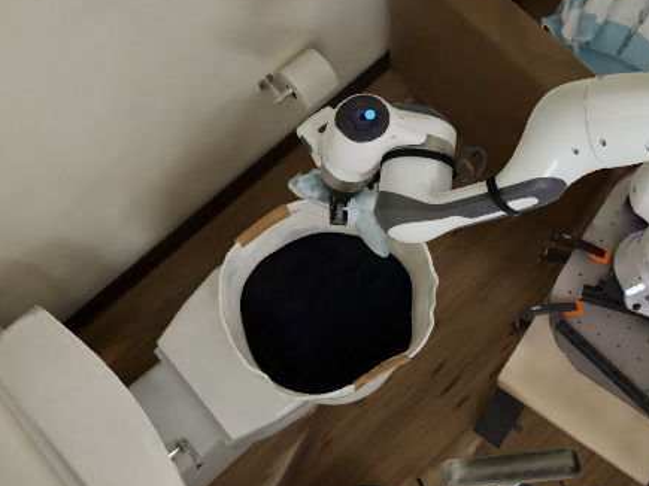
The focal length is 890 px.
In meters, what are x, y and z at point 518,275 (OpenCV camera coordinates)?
(0.546, 0.089, 2.517)

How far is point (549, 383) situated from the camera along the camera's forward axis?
5.394ft

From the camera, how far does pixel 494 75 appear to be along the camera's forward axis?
6.816 feet

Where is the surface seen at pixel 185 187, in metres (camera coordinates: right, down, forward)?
(-0.365, -0.148, 2.342)

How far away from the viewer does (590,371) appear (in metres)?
1.632

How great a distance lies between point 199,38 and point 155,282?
951mm

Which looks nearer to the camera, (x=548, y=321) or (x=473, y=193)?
(x=473, y=193)

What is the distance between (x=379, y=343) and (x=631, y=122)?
3.162 feet

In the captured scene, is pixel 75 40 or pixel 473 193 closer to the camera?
pixel 473 193

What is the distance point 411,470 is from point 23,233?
1.167 metres

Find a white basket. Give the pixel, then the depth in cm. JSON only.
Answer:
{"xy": [422, 304], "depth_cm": 178.5}

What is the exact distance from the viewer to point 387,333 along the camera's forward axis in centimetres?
185.7

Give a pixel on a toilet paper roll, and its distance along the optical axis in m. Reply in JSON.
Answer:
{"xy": [311, 69], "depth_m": 2.144}

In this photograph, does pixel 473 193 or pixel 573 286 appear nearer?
pixel 473 193

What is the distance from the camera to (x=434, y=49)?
2.255 metres

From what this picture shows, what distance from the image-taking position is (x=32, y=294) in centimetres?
218.2

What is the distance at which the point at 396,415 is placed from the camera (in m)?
2.433

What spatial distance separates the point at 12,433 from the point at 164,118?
0.743 m

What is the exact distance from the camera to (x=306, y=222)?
186.0 cm
